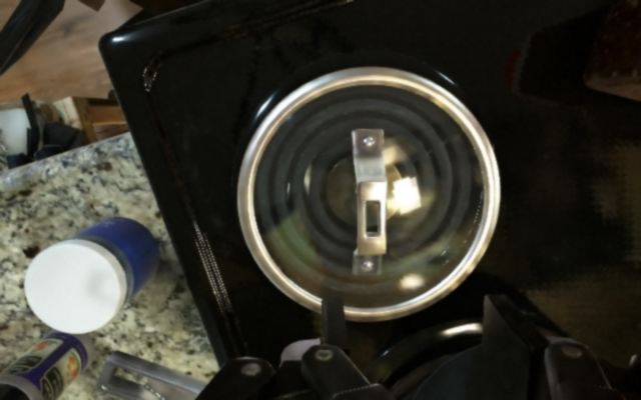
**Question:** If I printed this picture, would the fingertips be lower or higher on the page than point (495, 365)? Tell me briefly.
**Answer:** The fingertips are higher in the picture.

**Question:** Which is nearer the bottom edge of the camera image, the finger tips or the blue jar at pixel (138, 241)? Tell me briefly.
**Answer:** The finger tips are nearer the bottom of the camera image than the blue jar at pixel (138, 241).

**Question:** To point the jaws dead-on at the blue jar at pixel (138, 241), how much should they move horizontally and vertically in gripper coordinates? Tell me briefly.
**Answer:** Move 17.4 cm left and 2.7 cm down.

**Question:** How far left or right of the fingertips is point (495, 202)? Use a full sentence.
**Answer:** In the left-right direction, point (495, 202) is displaced from the claw by 8.6 cm right.

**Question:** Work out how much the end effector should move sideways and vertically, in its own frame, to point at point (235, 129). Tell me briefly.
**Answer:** You'd move 9.0 cm left and 6.1 cm up.

